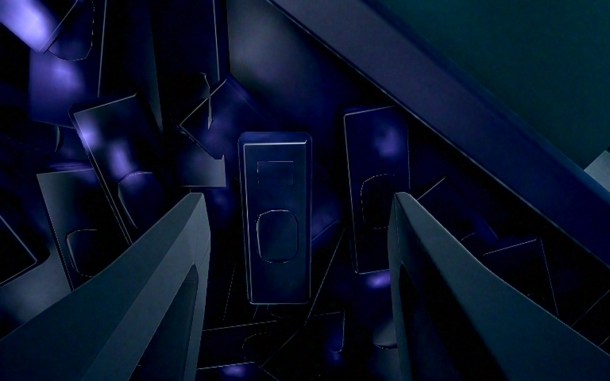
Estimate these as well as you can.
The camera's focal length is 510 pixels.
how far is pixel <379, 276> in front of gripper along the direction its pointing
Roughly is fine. Pixel <379, 276>: 1 centimeter.
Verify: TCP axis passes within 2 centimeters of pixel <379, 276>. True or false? false
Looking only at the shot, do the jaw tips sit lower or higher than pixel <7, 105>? The jaw tips are lower in the shot.
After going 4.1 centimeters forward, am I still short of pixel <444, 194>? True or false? false
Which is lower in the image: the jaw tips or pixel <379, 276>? In the image, pixel <379, 276> appears lower than the jaw tips.
